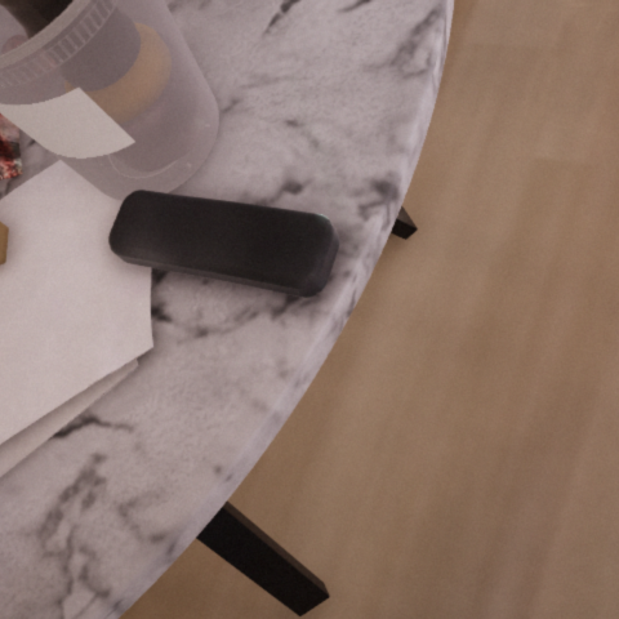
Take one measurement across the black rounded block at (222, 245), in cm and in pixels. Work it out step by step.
Physical size ≈ 4.0 cm
Endpoints: (216, 279), (231, 201)
Size in the image = √((231 - 216)² + (279 - 201)²) = 79 px
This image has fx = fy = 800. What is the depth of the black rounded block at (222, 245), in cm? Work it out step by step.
Distance = focal length × physical size / size in the image = 800 × 4.0 / 79 = 40.5 cm
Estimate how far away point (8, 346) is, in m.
0.437
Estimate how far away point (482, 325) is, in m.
1.119
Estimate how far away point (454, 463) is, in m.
1.063
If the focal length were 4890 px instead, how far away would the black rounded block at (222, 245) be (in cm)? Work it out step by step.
Distance = focal length × physical size / size in the image = 4890 × 4.0 / 79 = 247.6 cm
